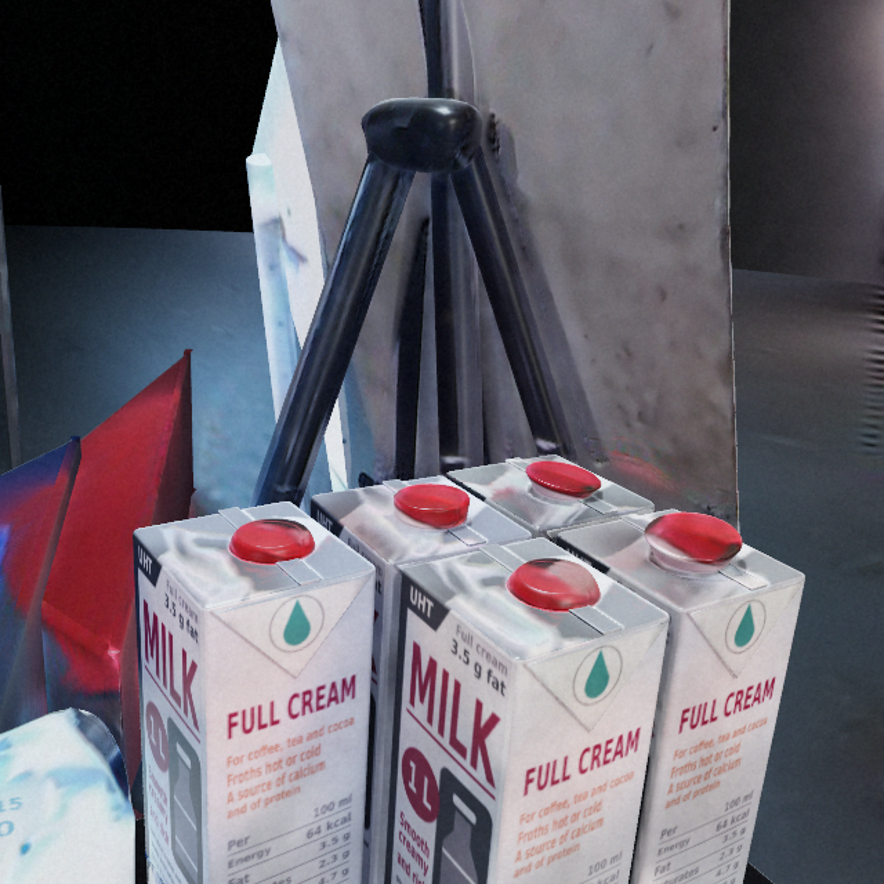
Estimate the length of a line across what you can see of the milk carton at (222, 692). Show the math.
True size ≈ 9.5 cm
Opposite edges: (139, 692), (369, 692)
Apparent size = 369 - 139 = 230 px
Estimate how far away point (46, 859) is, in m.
0.419
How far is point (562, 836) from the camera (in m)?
0.340
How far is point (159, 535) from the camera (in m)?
0.371
